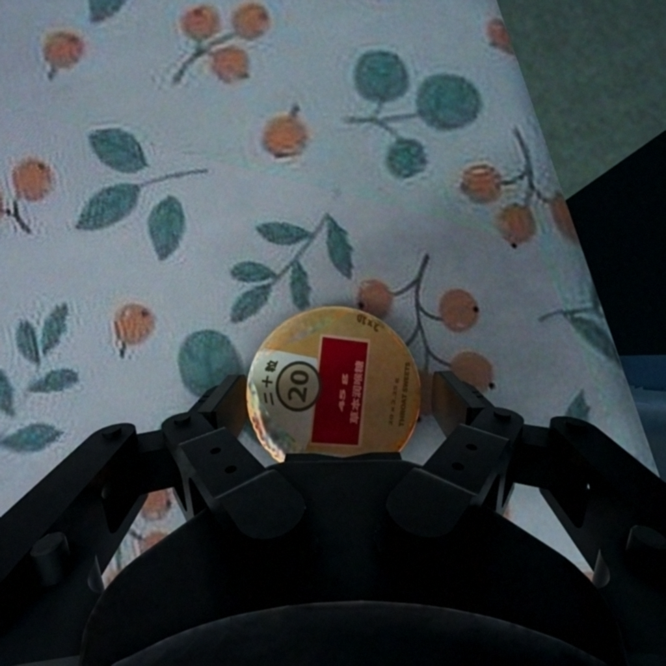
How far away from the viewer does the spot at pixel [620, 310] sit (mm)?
It's 254 mm away.

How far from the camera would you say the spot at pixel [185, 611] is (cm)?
Roughly 4.8 cm.

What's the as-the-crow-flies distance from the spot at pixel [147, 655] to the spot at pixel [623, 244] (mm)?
~325 mm

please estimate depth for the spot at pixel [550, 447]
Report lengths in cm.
Its depth is about 9.1 cm.

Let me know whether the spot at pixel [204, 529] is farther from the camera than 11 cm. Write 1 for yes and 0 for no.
0

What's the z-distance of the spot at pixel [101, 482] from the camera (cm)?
It's about 7.8 cm away.

